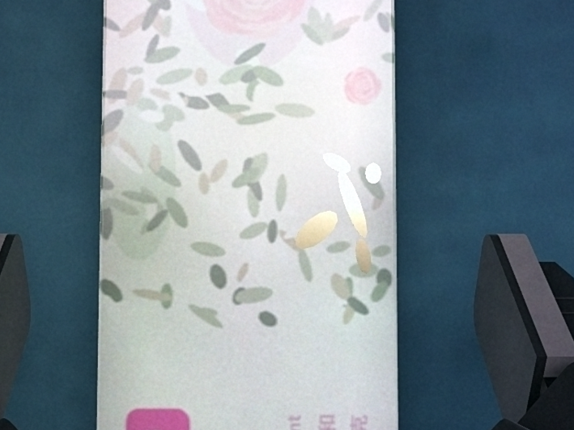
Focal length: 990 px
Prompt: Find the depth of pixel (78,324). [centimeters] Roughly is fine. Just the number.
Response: 23

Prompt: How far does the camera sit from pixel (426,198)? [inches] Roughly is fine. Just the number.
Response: 9

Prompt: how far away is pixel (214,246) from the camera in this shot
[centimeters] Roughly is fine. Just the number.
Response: 19

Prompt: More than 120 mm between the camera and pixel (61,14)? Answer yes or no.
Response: yes

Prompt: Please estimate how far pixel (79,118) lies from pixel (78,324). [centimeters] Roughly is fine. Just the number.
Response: 5

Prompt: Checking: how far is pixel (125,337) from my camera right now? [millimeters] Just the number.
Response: 187

